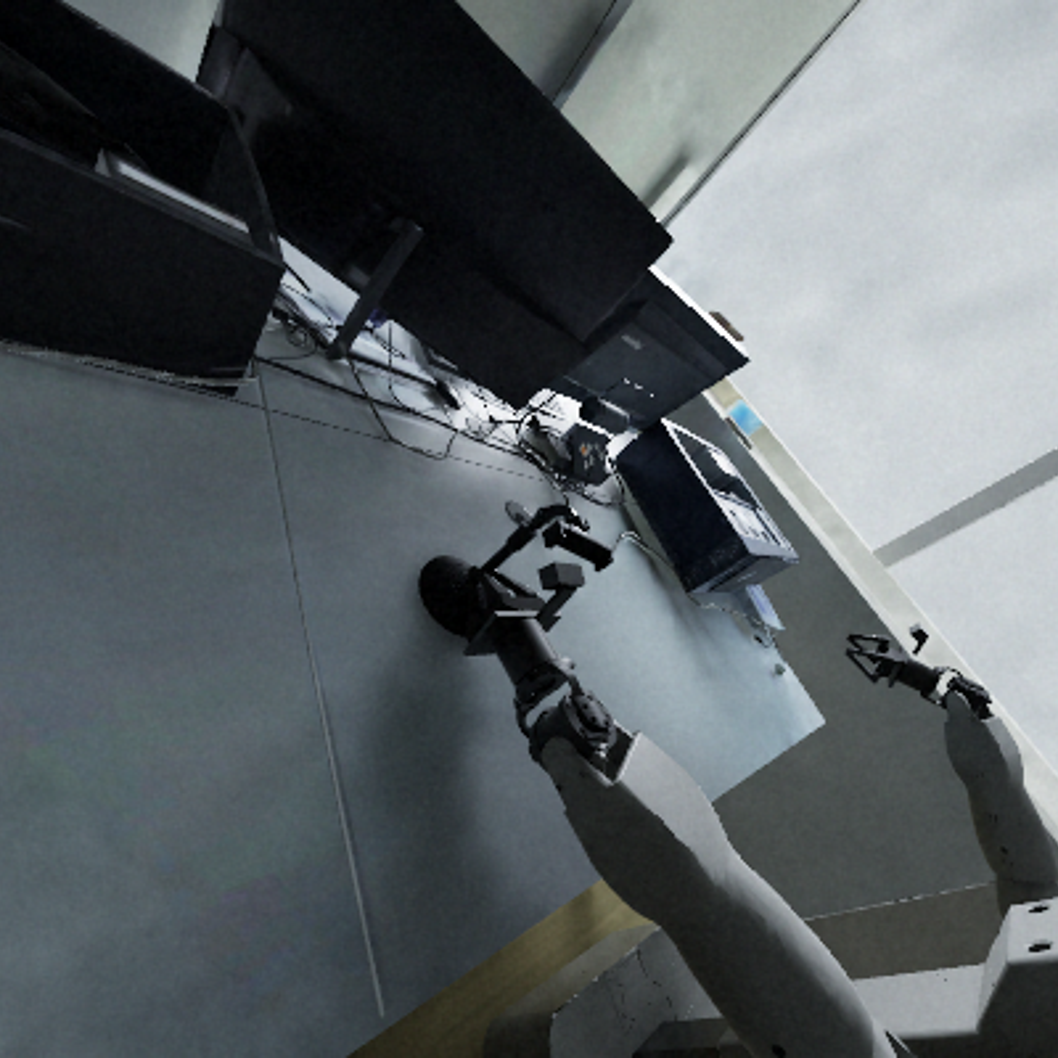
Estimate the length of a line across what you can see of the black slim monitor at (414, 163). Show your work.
True size ≈ 36.8 cm
Endpoints: (312, 259), (517, 69)
Size in the image = √((517 − 312)² + (259 − 69)²) = 280 px
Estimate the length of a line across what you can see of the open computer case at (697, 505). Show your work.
True size ≈ 47.2 cm
Endpoints: (646, 428), (751, 586)
Size in the image = √((751 − 646)² + (586 − 428)²) = 190 px
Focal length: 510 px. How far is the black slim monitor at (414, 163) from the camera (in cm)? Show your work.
Depth = focal length × true size ÷ size in the image = 510 × 36.8 ÷ 280 = 67.0 cm
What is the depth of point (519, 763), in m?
0.55
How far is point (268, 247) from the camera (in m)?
0.53
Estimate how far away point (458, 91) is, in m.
0.65
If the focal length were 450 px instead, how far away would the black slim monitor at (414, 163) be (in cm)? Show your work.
Depth = focal length × true size ÷ size in the image = 450 × 36.8 ÷ 280 = 59.1 cm
